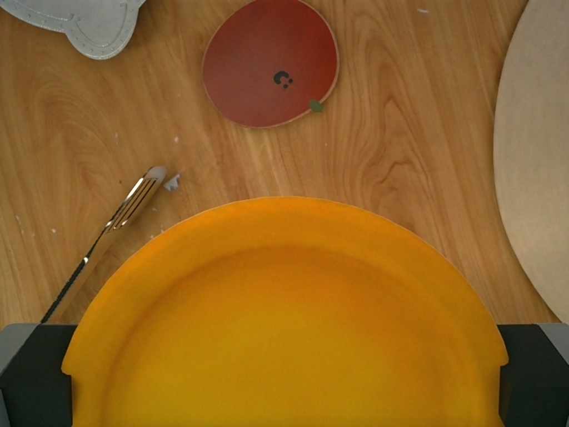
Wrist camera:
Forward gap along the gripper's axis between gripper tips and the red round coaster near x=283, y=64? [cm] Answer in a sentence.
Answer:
Only counting the approach direction, the red round coaster near x=283, y=64 is forward of the fingertip plane by 27.7 cm.
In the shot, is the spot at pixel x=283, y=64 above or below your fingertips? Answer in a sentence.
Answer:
The spot at pixel x=283, y=64 appears above the fingertips in the shot.
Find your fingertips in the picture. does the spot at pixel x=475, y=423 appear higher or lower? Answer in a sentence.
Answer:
The spot at pixel x=475, y=423 is lower in the picture.
